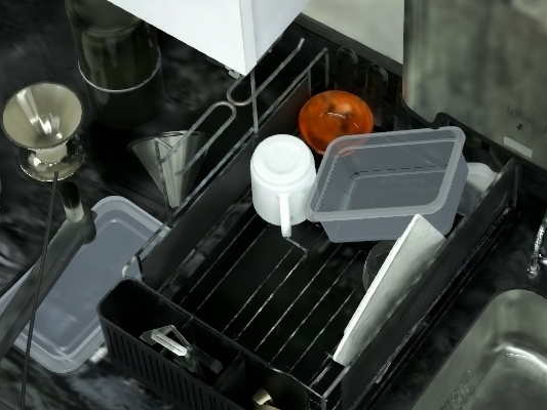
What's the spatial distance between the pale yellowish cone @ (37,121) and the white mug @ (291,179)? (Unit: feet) roughly 1.3 feet
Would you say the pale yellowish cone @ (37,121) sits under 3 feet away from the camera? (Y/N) N
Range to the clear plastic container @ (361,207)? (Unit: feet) About 7.2 feet.
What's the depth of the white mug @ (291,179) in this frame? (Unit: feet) Close to 7.0 feet.
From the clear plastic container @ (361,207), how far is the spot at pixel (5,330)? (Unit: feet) It comes to 2.2 feet.
